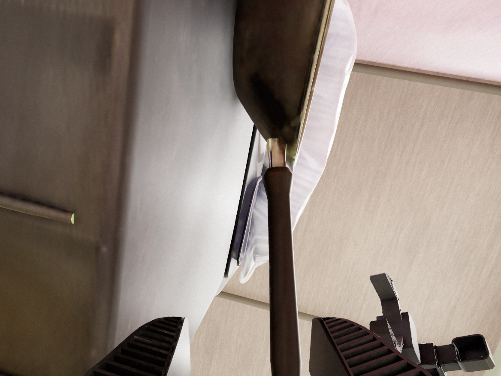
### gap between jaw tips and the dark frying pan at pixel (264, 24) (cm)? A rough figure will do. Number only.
19

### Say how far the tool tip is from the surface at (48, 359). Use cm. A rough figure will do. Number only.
11

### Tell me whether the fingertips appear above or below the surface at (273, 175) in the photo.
below

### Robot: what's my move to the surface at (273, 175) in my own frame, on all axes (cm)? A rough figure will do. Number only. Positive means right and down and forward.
+2, -4, +14

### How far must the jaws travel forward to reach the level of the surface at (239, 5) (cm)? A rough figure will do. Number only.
17

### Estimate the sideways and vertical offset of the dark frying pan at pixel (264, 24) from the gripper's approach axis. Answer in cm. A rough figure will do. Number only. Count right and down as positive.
+2, -13

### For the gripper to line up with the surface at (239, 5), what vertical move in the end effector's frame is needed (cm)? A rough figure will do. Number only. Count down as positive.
-15

